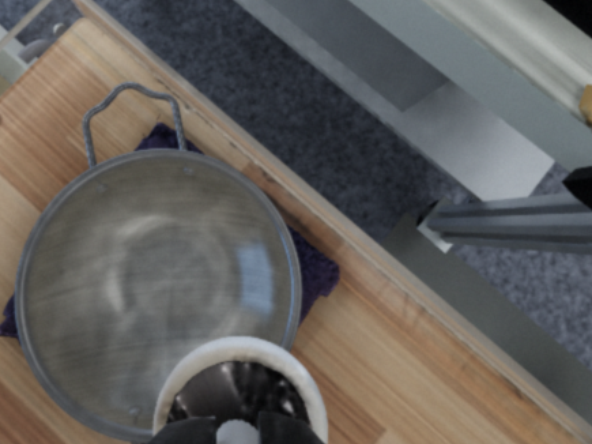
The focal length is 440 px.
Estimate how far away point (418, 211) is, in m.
0.731
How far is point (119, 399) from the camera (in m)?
0.159
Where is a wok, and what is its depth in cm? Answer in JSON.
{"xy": [166, 239], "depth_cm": 18.6}
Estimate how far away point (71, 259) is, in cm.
17.2
